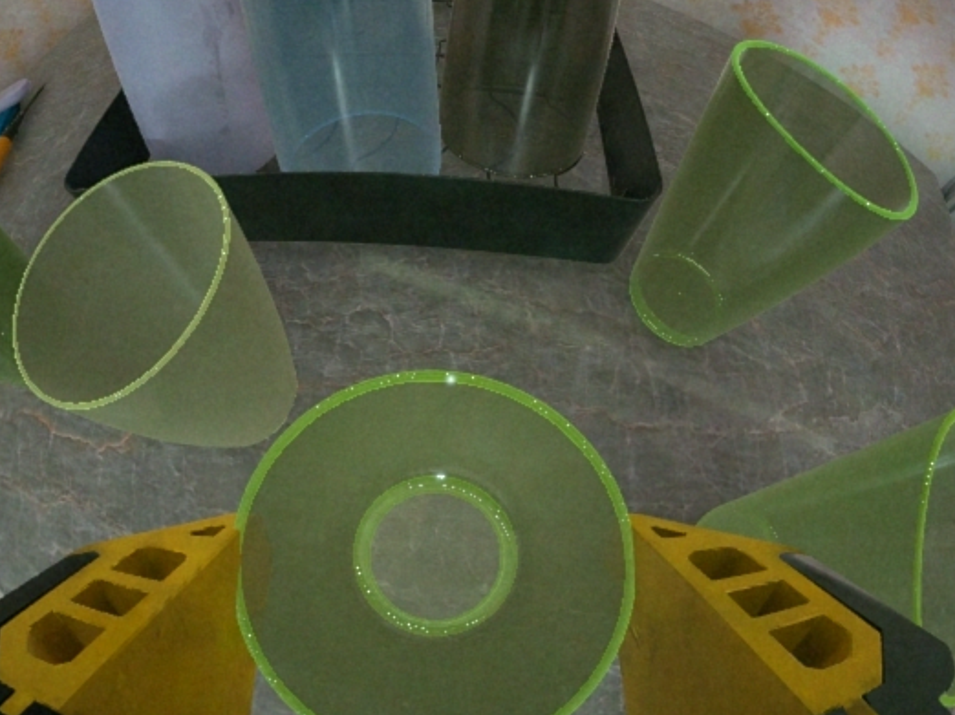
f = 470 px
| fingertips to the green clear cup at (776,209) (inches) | 5.4 |
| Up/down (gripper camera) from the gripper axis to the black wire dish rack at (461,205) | up |
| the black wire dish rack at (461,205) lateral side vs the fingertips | right |
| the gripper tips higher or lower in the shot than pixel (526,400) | lower |
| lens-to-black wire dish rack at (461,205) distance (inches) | 7.1 |
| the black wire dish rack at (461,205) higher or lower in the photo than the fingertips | higher |
